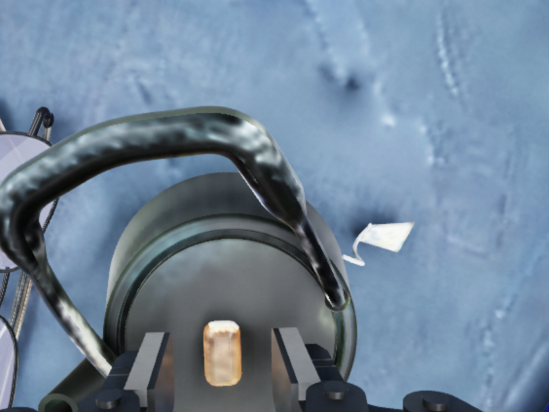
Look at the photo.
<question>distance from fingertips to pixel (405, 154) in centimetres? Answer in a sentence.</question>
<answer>Measured at the fingertips, my distance to pixel (405, 154) is 12.0 centimetres.</answer>
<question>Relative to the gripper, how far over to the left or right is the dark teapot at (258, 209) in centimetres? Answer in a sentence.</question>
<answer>To line the gripper up with the dark teapot at (258, 209), it needs to move 1.2 centimetres to the right.</answer>
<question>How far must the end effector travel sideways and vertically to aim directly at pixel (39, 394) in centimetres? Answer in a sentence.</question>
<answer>For a straight-on approach to pixel (39, 394), shift the end effector 7.6 centimetres to the left and 4.4 centimetres down.</answer>
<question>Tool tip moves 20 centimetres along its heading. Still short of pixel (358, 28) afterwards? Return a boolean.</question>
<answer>False</answer>
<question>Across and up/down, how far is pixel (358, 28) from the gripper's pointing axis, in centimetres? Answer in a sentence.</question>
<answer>The in-plane displacement from the gripper axis to pixel (358, 28) amounts to 5.3 centimetres to the right and 10.3 centimetres up.</answer>
